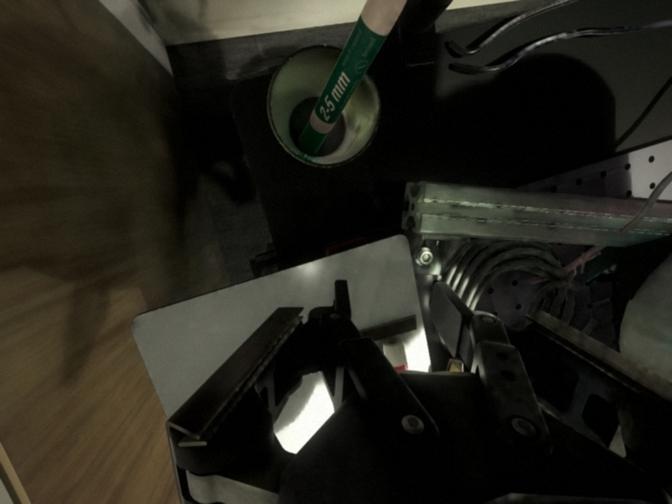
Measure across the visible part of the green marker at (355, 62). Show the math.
Actual span ~ 1.7 cm
Edges: (340, 55), (367, 68)
Apparent span = sqrt((367 - 340)**2 + (68 - 55)**2) = 30 px
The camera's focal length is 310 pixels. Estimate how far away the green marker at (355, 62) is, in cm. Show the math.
Depth = focal length * actual span / apparent span = 310 * 1.7 / 30 = 17.6 cm
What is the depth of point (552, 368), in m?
0.122
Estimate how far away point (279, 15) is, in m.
1.006
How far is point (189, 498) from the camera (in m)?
0.075
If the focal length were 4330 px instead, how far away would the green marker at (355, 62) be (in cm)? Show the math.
Depth = focal length * actual span / apparent span = 4330 * 1.7 / 30 = 245.4 cm
